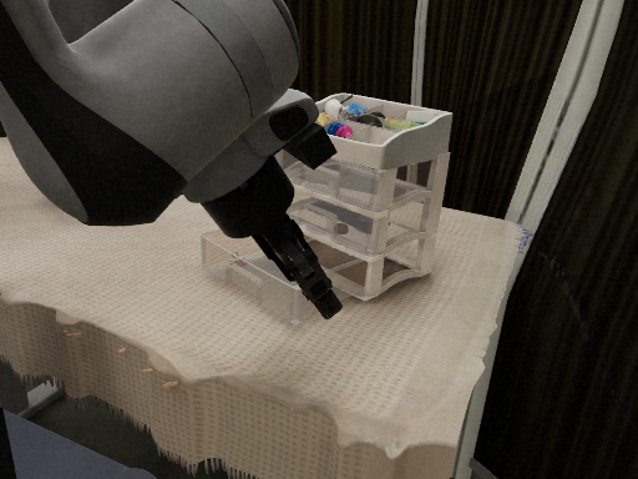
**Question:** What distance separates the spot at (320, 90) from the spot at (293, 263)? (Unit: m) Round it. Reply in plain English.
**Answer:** The spot at (320, 90) and the spot at (293, 263) are 1.22 meters apart.

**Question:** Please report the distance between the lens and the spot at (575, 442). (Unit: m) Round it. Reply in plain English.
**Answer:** The camera is separated from the spot at (575, 442) by 1.08 meters.

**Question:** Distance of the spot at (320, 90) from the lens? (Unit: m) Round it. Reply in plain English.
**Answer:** From the lens, the spot at (320, 90) is about 1.56 meters away.

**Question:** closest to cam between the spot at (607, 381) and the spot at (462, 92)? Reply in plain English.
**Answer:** The spot at (607, 381) and the spot at (462, 92) differ in depth, and the closer of them is the spot at (607, 381).

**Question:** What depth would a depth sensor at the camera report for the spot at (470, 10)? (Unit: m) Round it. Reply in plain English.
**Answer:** The z-distance from the camera to the spot at (470, 10) is 1.26 meters.

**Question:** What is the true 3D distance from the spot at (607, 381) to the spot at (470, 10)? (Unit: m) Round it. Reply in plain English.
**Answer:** The spot at (607, 381) and the spot at (470, 10) are 0.87 meters apart.

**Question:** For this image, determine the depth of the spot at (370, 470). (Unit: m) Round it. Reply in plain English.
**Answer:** The z-distance from the camera to the spot at (370, 470) is 0.50 meters.

